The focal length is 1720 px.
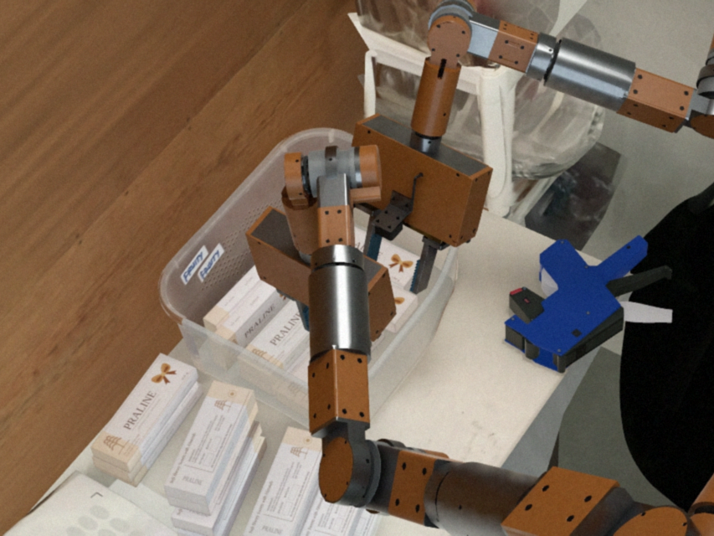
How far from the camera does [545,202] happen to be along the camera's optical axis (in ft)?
8.497

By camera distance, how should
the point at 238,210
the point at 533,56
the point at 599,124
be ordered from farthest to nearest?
1. the point at 599,124
2. the point at 238,210
3. the point at 533,56

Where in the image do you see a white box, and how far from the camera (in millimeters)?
(202, 445), 1978 millimeters

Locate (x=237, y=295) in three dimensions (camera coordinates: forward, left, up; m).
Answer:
(2.153, 0.150, -0.034)

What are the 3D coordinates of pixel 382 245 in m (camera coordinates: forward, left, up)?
(2.225, -0.033, 0.029)

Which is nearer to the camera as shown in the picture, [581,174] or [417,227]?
[417,227]

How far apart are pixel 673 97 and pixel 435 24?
269 mm

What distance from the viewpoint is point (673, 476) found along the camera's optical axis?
2.420 metres

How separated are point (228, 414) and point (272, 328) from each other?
164mm

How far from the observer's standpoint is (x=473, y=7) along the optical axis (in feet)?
6.184

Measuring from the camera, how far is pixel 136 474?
6.676 feet

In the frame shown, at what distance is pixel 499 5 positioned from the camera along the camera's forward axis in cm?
212.5

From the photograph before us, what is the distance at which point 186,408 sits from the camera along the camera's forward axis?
6.884 feet

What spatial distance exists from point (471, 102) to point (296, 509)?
0.665m

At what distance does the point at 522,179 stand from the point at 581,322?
10.97 inches

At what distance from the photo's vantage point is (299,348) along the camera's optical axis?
2.114 m

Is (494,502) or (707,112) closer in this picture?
(494,502)

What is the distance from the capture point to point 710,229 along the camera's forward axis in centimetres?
247.9
